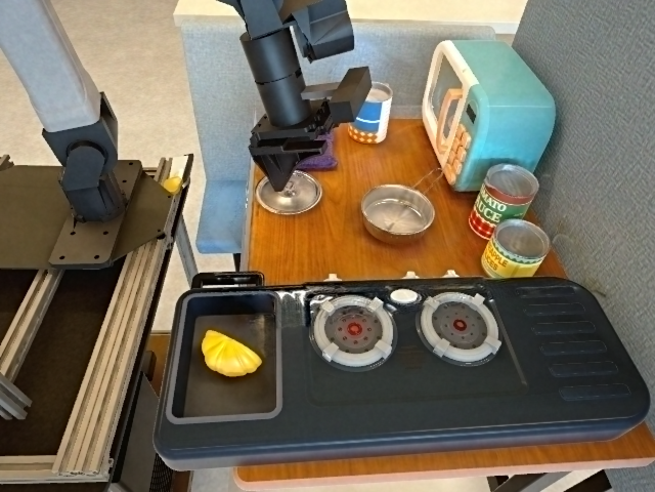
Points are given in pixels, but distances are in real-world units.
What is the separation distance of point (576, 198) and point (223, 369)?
1.562 feet

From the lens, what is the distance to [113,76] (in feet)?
7.19

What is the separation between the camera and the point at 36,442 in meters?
0.45

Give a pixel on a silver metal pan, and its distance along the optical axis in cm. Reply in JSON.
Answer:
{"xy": [396, 221], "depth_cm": 62.4}

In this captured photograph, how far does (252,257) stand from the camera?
0.57m

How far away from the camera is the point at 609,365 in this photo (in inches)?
17.41

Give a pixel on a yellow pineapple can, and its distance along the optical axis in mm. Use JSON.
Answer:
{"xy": [530, 243], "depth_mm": 542}

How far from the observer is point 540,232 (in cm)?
54.9

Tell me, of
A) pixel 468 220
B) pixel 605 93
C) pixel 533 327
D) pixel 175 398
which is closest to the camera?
pixel 175 398

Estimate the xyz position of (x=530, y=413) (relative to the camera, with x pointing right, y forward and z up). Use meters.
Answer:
(0.186, 0.407, -0.154)

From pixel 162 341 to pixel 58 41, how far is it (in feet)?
2.54

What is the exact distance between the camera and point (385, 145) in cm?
74.7

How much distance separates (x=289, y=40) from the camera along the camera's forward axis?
0.49 metres

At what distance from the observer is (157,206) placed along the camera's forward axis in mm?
617

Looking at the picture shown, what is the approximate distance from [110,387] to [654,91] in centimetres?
62.9

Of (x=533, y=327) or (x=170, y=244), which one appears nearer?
(x=533, y=327)

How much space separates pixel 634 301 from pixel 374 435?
32.1 centimetres

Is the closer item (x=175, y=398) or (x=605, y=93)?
(x=175, y=398)

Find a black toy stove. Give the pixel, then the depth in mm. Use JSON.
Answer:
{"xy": [532, 334], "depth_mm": 463}

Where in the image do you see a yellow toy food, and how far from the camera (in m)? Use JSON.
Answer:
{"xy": [231, 363], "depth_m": 0.419}

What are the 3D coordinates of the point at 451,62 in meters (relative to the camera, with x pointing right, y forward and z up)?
(0.181, 0.646, 0.267)
